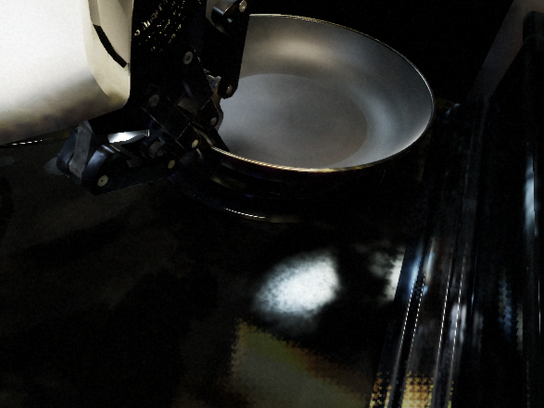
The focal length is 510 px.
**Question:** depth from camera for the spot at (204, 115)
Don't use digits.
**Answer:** two hundred seventy-seven millimetres

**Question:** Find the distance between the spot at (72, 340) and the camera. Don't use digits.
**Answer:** two hundred sixty-seven millimetres

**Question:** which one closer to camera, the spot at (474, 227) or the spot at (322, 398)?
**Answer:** the spot at (322, 398)

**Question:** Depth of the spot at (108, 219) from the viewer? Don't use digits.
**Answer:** three hundred twenty-eight millimetres

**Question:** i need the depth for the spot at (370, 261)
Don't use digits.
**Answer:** three hundred thirty-five millimetres

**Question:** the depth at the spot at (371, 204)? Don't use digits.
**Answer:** three hundred seventy-three millimetres

